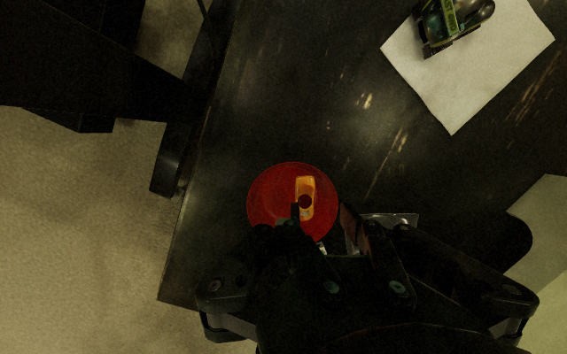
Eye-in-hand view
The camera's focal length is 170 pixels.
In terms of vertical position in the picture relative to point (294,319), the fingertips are further up.
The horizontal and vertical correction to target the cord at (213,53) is 17.4 cm left and 22.1 cm up.
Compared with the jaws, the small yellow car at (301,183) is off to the left.
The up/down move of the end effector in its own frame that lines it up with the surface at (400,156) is 3.9 cm up.
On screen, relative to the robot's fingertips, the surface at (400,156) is higher.
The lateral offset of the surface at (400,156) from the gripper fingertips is 14.0 cm right.
